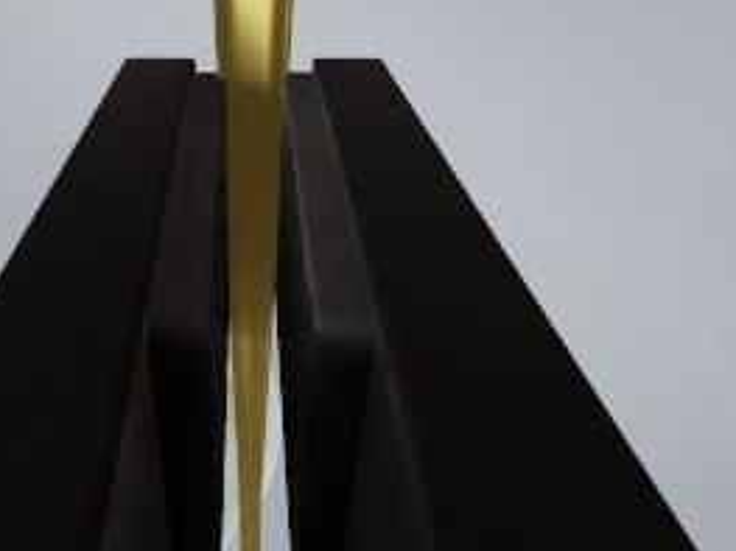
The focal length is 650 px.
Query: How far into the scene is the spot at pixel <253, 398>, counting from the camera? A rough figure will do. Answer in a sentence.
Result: It's 8 cm away.
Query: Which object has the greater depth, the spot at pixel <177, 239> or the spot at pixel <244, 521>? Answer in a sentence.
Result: My answer is the spot at pixel <244, 521>.
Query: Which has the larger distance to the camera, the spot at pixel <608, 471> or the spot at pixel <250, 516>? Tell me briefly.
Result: the spot at pixel <250, 516>
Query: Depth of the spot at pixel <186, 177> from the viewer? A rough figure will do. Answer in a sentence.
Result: The depth is 4 cm.
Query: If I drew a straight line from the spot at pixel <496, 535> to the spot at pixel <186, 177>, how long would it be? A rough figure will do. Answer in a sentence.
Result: They're about 3 cm apart.
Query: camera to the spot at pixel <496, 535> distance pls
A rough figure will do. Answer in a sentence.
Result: It's about 2 cm away.
